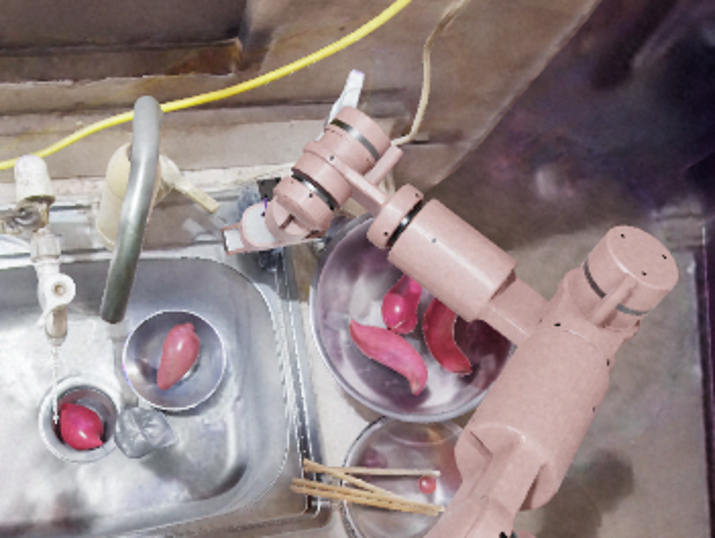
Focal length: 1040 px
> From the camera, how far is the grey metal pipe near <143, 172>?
821 millimetres
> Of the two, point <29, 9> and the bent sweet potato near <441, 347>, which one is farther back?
the bent sweet potato near <441, 347>
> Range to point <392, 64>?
1192 millimetres
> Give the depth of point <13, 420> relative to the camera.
1304 millimetres
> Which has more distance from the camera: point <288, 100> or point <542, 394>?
point <288, 100>
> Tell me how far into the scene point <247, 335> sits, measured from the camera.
1353 millimetres
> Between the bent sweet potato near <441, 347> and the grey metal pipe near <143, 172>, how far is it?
509 millimetres
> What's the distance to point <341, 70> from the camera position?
1184 millimetres
